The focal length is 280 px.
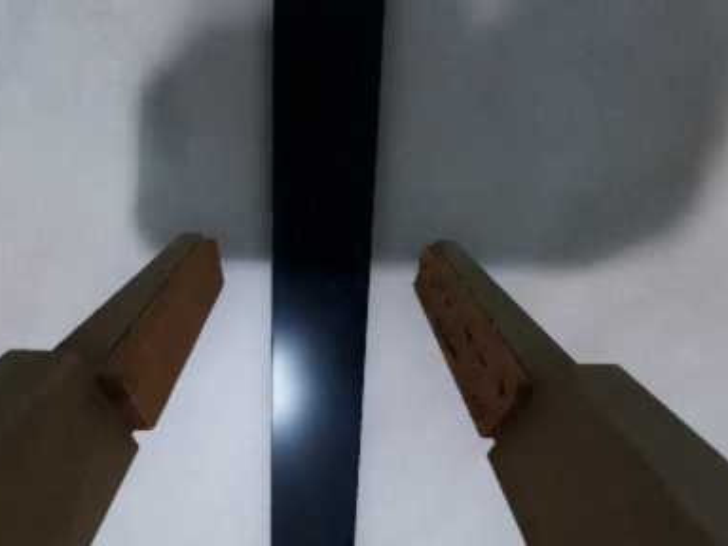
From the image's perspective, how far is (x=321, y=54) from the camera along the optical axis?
0.07 metres

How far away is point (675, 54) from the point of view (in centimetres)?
9.7

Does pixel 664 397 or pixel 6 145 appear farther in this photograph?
pixel 664 397

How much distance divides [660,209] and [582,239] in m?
0.03

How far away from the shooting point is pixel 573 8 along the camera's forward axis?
8.9 centimetres

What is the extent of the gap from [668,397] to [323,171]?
0.14 m

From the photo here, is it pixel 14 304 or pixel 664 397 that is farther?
pixel 664 397

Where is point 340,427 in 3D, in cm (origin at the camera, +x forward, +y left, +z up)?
(9.2, 1.0, -5.0)

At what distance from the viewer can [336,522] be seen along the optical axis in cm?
9.6

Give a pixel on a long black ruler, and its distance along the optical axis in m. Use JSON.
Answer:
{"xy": [328, 340], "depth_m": 0.087}

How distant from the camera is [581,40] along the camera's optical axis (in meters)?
0.09

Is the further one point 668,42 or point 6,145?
point 668,42

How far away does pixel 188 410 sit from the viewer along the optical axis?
0.279 feet

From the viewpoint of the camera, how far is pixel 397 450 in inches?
3.95

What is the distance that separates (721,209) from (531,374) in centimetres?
11.6

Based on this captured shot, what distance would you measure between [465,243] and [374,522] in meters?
0.10

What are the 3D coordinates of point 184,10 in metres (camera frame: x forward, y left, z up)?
(0.070, 0.050, 0.072)

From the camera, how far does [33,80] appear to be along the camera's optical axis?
0.06 metres
